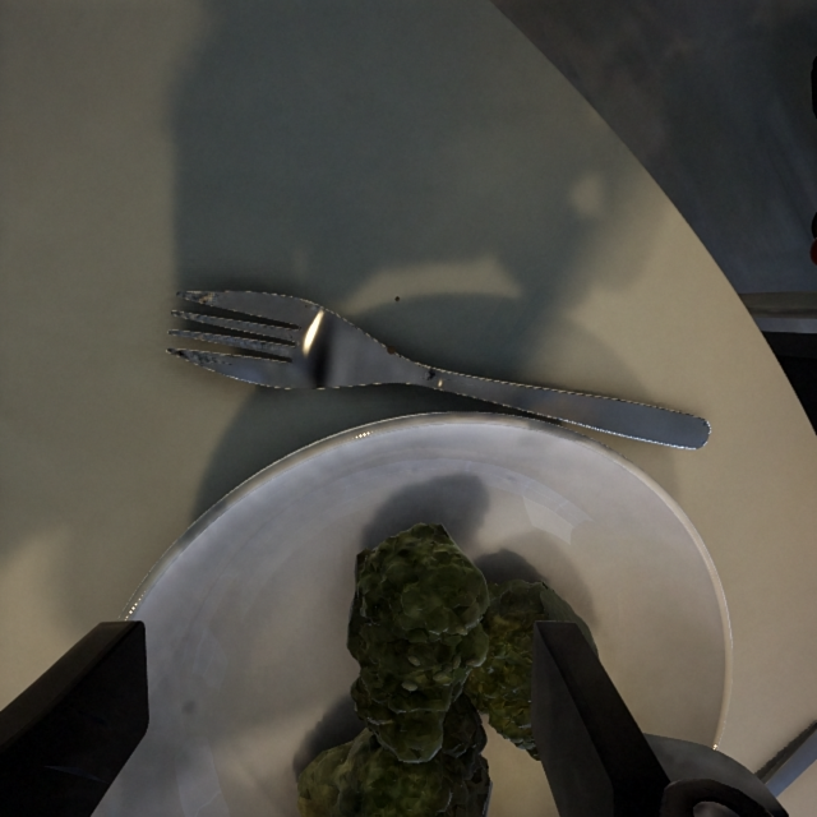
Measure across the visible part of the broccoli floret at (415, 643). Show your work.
True span ~ 4.2 cm
Opposite edges: (346, 643), (488, 643)
Span in pixels = 488 - 346 = 142 px
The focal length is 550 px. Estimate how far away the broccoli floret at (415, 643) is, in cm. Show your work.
Depth = focal length * true span / span in pixels = 550 * 4.2 / 142 = 16.3 cm
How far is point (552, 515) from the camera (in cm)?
18.5
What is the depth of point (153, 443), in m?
0.171
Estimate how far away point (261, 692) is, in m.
0.181
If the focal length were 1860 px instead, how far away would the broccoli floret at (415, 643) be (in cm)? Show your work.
Depth = focal length * true span / span in pixels = 1860 * 4.2 / 142 = 55.0 cm
